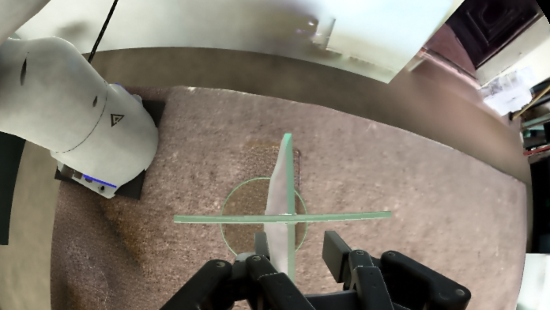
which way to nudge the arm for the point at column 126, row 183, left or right Left, judging by the image.
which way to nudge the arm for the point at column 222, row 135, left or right Left, judging by the image.
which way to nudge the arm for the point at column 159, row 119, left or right Left, judging by the image.
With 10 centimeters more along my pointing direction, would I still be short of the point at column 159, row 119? Yep
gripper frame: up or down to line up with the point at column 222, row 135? In gripper coordinates, the vertical direction toward the point at column 222, row 135 is up.
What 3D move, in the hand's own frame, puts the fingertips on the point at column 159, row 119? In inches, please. Shift 7.2 inches to the left, 4.5 inches up and 8.8 inches forward.
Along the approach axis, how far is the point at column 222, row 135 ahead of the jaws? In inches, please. Roughly 8.6 inches.
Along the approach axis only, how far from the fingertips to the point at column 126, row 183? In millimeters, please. That'd be 182 millimeters.
